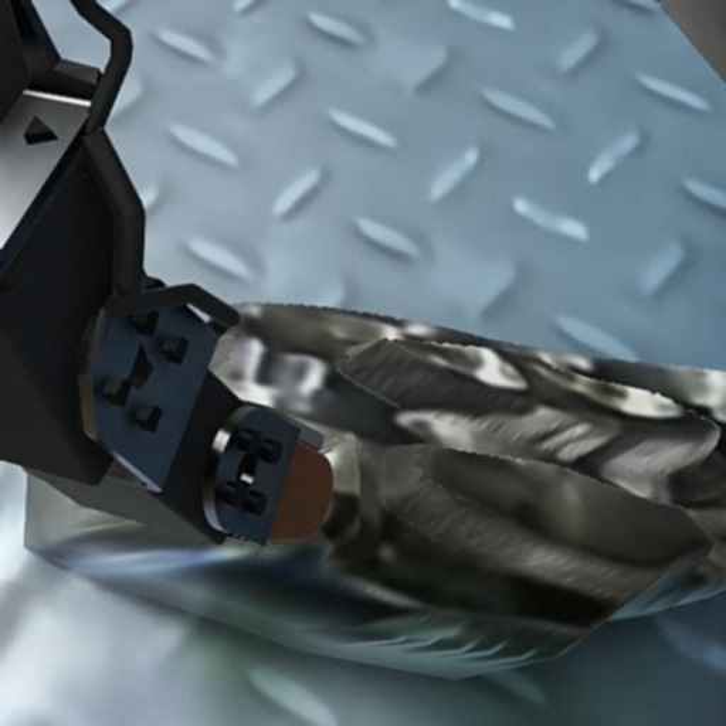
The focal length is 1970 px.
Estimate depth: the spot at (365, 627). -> Approximately 39.1 cm
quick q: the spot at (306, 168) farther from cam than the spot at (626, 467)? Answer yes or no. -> Yes
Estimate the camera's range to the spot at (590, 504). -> Approximately 38.3 cm
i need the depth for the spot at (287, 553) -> Approximately 38.7 cm
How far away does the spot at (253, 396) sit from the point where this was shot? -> Approximately 41.7 cm
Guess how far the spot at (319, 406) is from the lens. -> Approximately 41.4 cm
